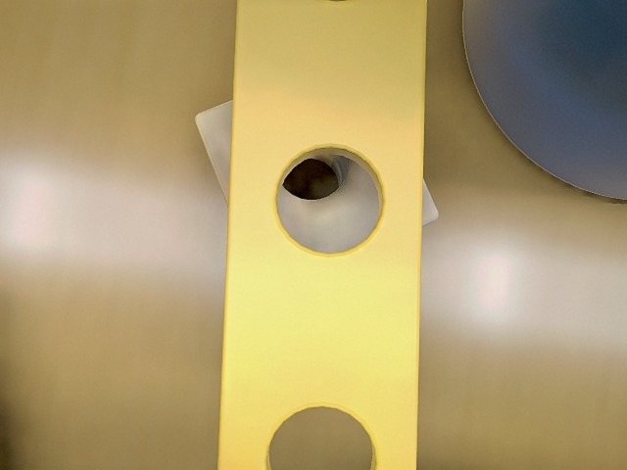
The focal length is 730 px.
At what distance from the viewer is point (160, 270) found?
138mm

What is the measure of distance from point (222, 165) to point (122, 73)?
40 mm

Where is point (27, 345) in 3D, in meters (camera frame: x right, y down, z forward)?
(-0.053, 0.021, 0.137)

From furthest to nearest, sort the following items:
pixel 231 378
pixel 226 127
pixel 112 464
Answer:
1. pixel 112 464
2. pixel 226 127
3. pixel 231 378

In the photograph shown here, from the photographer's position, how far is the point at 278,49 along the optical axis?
0.283ft

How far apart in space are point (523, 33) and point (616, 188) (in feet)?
0.121

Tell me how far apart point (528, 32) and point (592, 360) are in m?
0.065

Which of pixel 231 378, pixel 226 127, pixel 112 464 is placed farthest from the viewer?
pixel 112 464

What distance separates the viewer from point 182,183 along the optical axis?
14.0cm

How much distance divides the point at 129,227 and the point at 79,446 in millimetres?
42

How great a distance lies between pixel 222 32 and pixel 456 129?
4.9 cm

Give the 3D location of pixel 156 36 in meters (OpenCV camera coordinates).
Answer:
(-0.030, -0.038, 0.142)

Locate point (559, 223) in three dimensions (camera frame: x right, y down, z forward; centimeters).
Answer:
(4.7, -0.2, 14.1)

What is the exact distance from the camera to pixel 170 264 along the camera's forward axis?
0.138 meters

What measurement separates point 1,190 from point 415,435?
0.312ft

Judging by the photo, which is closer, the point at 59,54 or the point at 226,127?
the point at 226,127

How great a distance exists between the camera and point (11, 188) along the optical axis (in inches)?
5.46

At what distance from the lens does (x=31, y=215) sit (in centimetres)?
13.9

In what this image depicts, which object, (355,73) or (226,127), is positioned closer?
(355,73)

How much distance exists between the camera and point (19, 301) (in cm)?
13.7

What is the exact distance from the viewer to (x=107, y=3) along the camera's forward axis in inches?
5.59

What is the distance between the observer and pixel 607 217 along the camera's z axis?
0.141m

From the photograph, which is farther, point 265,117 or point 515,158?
point 515,158
